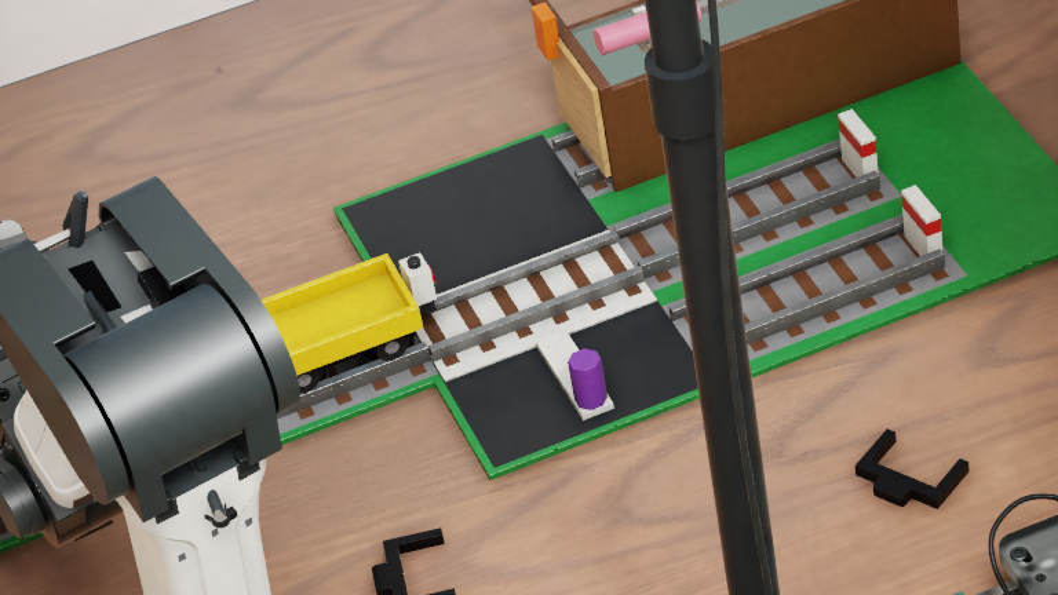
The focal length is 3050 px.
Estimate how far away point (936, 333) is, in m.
1.799
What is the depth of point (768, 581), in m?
1.440
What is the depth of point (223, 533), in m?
1.301
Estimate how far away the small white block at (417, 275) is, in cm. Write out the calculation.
Real size ≈ 3.1 cm
Opposite edges: (410, 256), (427, 302)
Apparent size = √((427 - 410)² + (302 - 256)²) = 49 px
Depth = focal length · real size / apparent size = 3050 · 3.1 / 49 = 193.0 cm
